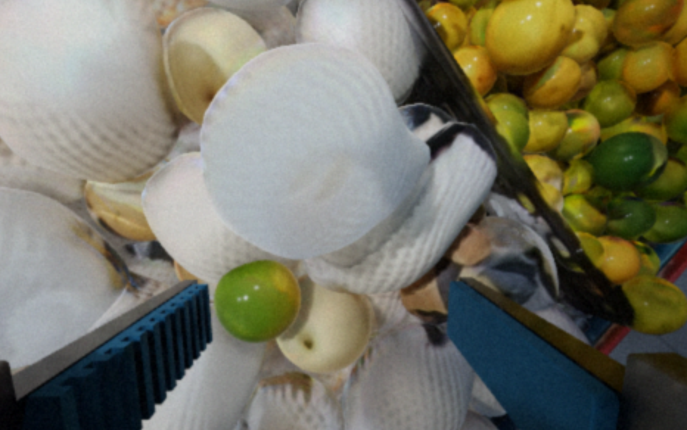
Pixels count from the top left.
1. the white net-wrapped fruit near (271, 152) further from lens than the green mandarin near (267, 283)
No.
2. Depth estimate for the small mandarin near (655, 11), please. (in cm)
29.8
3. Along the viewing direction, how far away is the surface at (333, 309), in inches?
8.9
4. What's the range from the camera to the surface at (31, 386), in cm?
3.7
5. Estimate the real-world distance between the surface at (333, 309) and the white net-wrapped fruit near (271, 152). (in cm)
14.2
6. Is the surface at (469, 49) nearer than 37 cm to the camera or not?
Yes.
